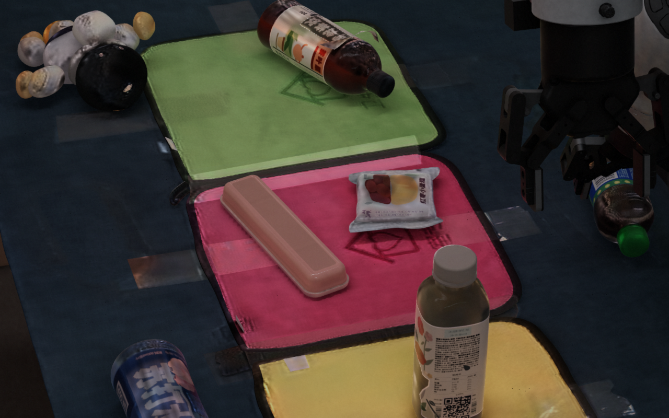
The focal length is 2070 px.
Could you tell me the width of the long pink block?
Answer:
I'd say 0.05 meters.
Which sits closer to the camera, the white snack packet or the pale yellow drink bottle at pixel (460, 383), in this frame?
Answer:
Going with the pale yellow drink bottle.
